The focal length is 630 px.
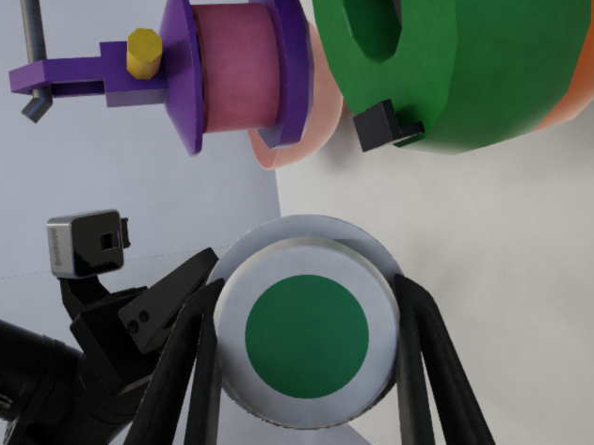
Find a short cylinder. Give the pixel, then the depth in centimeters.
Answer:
[310, 277], 12.3 centimeters

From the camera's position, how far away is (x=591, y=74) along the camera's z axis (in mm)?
183

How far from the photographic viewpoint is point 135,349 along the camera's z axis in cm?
36.5

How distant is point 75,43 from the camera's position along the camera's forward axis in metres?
0.786

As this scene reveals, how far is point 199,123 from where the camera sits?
1.145 feet

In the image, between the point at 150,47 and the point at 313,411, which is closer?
the point at 313,411

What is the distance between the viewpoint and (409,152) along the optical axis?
46.5cm

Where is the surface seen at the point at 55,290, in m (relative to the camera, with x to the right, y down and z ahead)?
(-0.298, 0.083, 0.787)

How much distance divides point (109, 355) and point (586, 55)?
0.282m

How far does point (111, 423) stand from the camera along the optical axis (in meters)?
0.419

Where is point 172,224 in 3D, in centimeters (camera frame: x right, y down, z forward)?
(-16.1, 0.2, 82.4)

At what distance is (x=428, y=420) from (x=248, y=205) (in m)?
0.752

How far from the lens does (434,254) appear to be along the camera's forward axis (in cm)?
44.9

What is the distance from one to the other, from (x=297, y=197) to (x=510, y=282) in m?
0.425

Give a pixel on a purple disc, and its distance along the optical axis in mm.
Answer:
(283,7), 353 mm

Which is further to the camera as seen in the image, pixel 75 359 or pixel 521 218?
pixel 75 359

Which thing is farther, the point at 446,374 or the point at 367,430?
the point at 367,430

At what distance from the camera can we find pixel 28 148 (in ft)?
2.540
